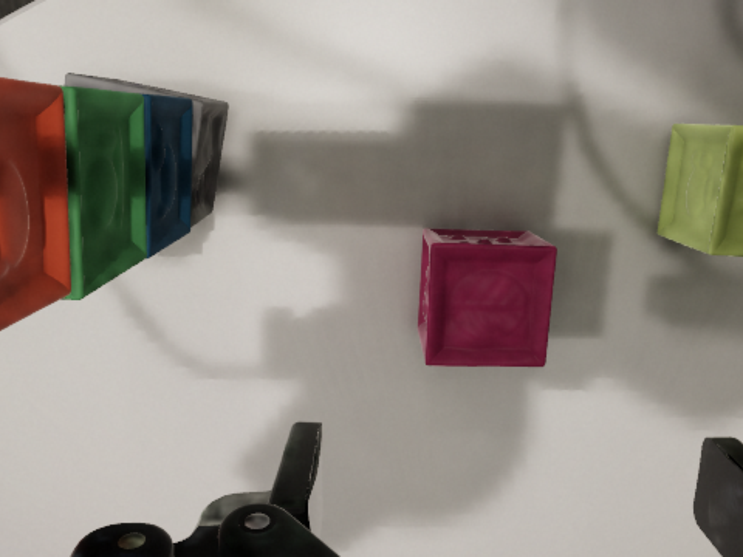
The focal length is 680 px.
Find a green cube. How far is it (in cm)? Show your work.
Position in the image: (110, 169)
Edge pixels: (102, 89), (103, 284)
Size in pixels = sqrt((103 - 102)^2 + (284 - 89)^2) = 195 px
Physical size: about 5.3 cm
Depth = focal length * physical size / size in pixels = 680 * 5.3 / 195 = 18.5 cm
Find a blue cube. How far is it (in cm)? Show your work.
Position in the image: (166, 174)
Edge pixels: (167, 96), (171, 244)
Size in pixels = sqrt((171 - 167)^2 + (244 - 96)^2) = 148 px
Physical size: about 5.3 cm
Depth = focal length * physical size / size in pixels = 680 * 5.3 / 148 = 24.4 cm
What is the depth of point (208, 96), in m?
0.321
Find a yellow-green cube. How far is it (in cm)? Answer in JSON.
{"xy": [736, 197], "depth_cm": 28.6}
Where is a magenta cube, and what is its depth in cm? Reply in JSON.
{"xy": [465, 302], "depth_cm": 29.5}
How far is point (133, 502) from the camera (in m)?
0.371
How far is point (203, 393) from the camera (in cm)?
35.7
